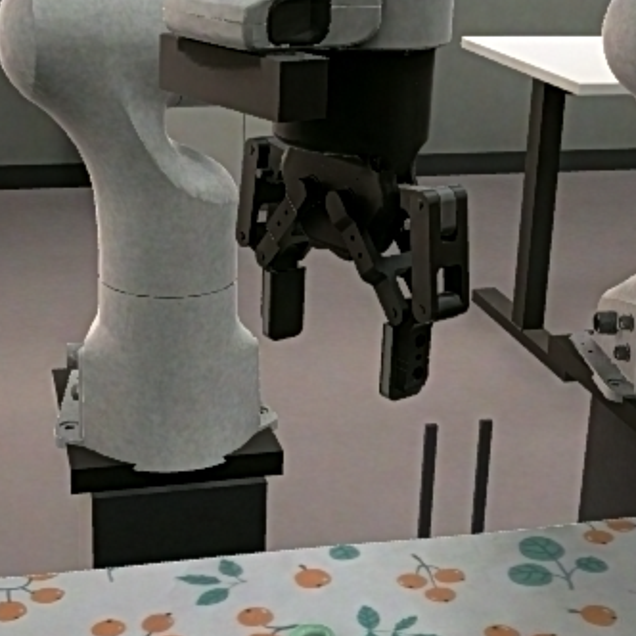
1. The spot at pixel x=361, y=198 is less than 80cm from camera, true?
A. No B. Yes
B
2. Say the depth of the spot at pixel x=182, y=623.
A. 173.9cm B. 84.0cm
B
3. In this picture, how far from the camera is the spot at pixel x=399, y=269?
A. 58.3cm B. 99.2cm
A
4. In this picture, how far from the camera is the spot at pixel x=238, y=46?
A. 29.9cm B. 51.3cm C. 87.9cm
B
